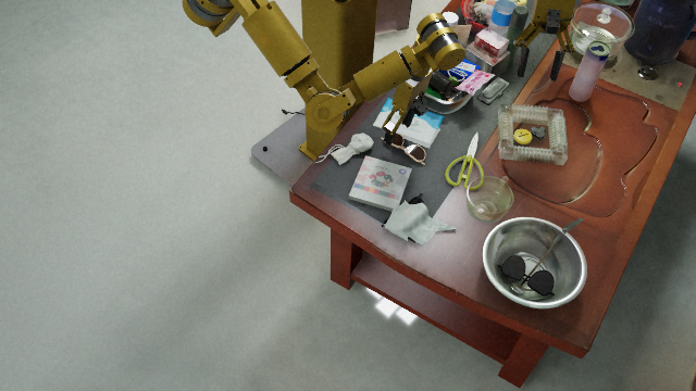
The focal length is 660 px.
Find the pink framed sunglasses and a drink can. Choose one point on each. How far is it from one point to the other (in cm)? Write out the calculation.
Pink framed sunglasses: pixel (412, 152), depth ≈ 169.0 cm
Drink can: pixel (594, 62), depth ≈ 170.4 cm
Gap in the image plane ≈ 52.2 cm
Depth gap = 170.4 − 169.0 = 1.4 cm
Total distance = √(gap in the image plane² + depth gap²) = √(52.2² + 1.4²) = 52.2 cm
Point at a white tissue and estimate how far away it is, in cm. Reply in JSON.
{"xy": [419, 228], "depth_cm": 156.9}
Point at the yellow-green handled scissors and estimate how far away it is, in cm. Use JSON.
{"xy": [473, 144], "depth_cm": 172.0}
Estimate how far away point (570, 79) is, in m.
1.88
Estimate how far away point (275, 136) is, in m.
2.39
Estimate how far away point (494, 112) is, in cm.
179.8
